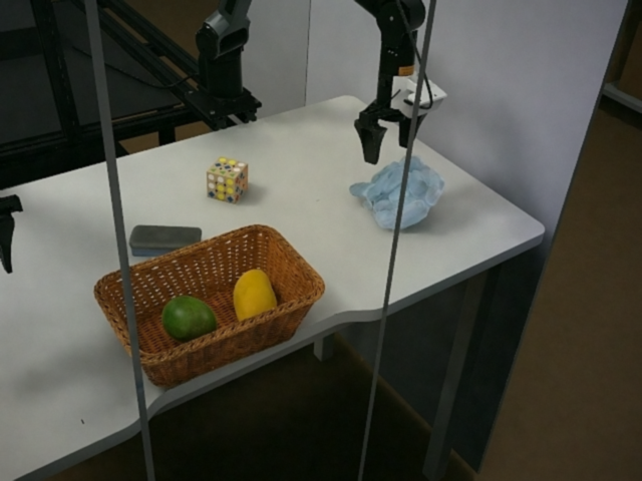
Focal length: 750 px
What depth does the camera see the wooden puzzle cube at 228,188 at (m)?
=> 1.3 m
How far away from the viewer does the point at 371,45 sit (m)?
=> 1.6 m
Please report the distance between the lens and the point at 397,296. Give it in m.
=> 1.2 m
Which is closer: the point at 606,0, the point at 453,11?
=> The point at 606,0
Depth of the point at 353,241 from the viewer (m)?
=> 1.3 m
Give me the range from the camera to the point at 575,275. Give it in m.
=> 2.4 m
